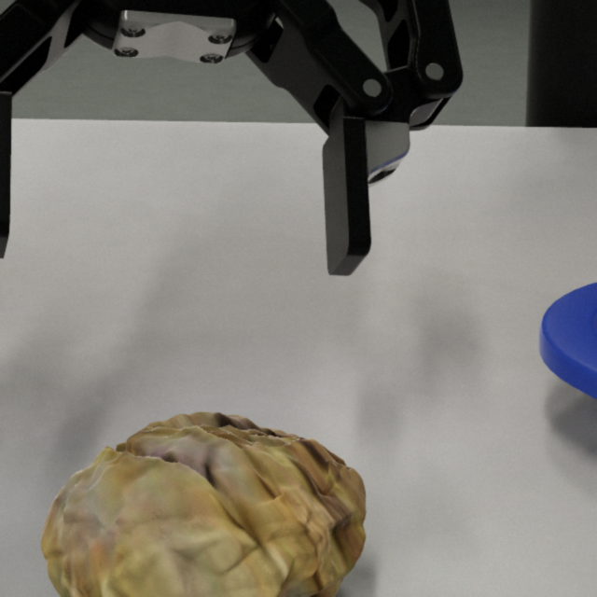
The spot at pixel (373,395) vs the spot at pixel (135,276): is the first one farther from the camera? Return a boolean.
false
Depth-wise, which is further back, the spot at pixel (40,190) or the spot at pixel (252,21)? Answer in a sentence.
It's the spot at pixel (40,190).
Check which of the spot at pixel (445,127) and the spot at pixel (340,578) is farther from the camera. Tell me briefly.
Looks like the spot at pixel (445,127).
